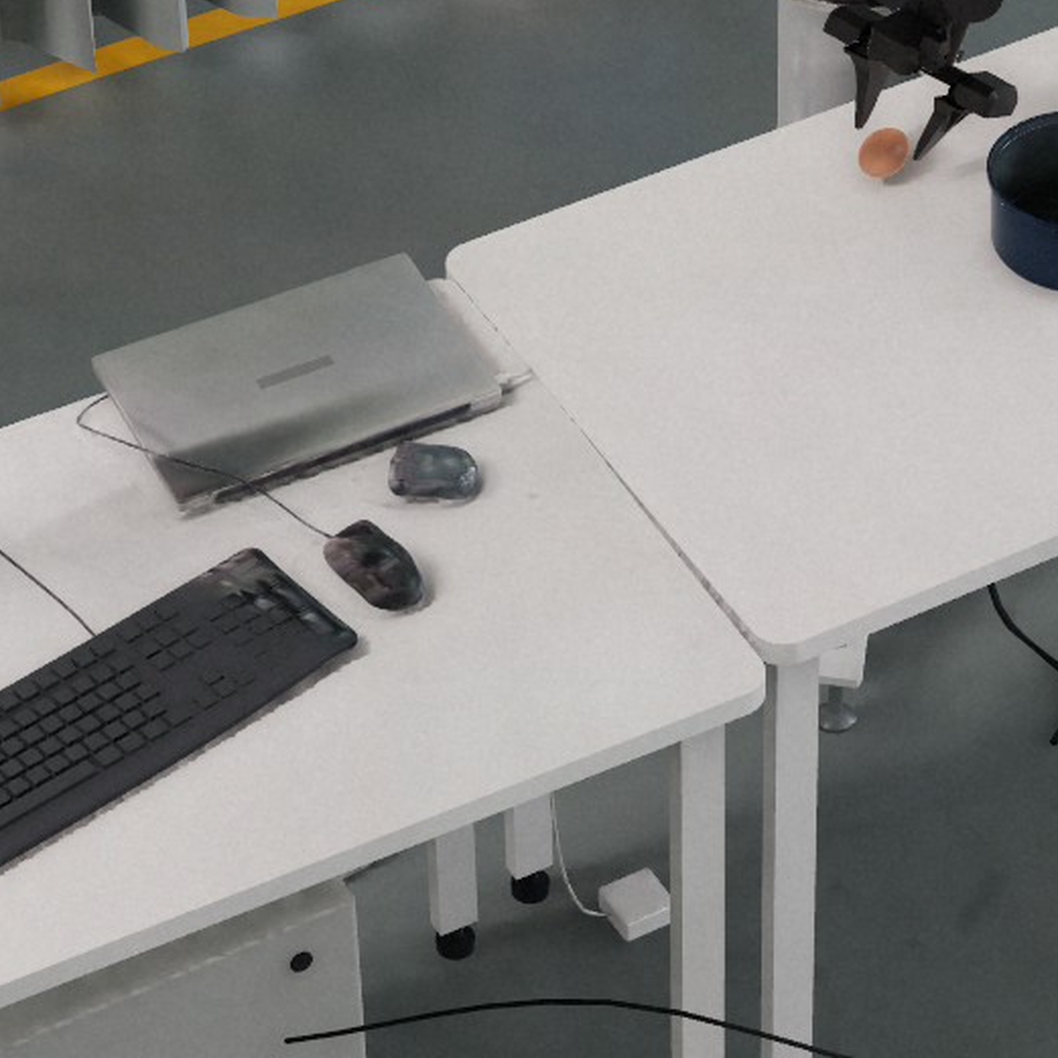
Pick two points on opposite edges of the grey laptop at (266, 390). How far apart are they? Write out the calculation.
Actual size: about 30.7 cm
Endpoints: (134, 435), (456, 326)
Size in pixels = sqrt((456 - 134)^2 + (435 - 326)^2) = 340 px
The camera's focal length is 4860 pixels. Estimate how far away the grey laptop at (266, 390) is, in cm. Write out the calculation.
Depth = focal length * actual size / size in pixels = 4860 * 30.7 / 340 = 438.8 cm
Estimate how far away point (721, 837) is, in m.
4.15
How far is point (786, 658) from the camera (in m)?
4.04
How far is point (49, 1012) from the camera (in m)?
4.24
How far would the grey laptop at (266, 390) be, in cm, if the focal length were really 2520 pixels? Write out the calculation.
Depth = focal length * actual size / size in pixels = 2520 * 30.7 / 340 = 227.5 cm
